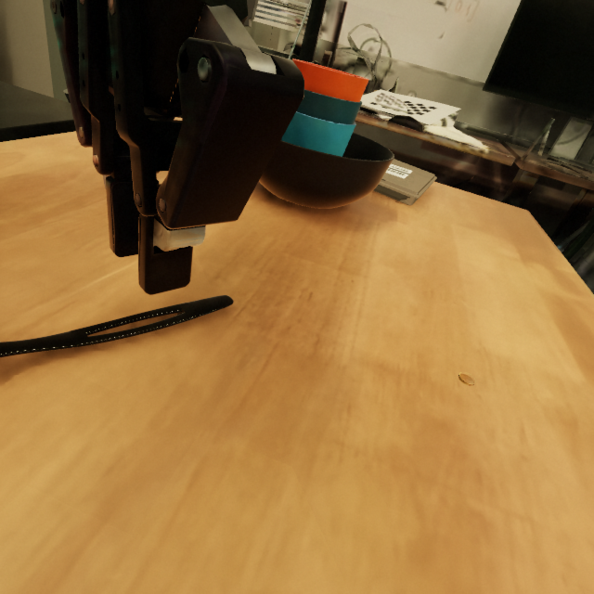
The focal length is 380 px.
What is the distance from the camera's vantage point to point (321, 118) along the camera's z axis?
1.194 ft

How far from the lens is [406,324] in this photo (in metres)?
0.264

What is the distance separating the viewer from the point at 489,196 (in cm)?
176.6

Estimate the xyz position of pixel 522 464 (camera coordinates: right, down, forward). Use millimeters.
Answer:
(110, 81, 184)

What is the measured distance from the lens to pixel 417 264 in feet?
1.156

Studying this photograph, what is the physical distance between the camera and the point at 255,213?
1.200 feet

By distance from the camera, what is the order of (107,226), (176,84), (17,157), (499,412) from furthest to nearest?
(17,157) > (107,226) > (499,412) > (176,84)

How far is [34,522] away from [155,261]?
0.097 m

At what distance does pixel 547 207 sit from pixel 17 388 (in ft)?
6.717

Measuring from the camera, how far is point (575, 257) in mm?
1045

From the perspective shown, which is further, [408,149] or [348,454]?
[408,149]

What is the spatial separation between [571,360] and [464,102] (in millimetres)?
1696

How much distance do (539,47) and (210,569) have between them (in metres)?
1.783

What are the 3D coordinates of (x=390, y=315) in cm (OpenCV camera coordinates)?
(6.6, 1.3, 26.9)

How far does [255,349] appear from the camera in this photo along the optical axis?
0.208 metres

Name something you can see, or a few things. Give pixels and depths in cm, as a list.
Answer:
- dark teal cup (321, 101): 35.5 cm
- black utensil (202, 304): 22.0 cm
- black bowl (280, 177): 36.5 cm
- orange cup (314, 74): 34.6 cm

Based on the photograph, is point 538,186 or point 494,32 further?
point 538,186

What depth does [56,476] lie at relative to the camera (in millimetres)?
132
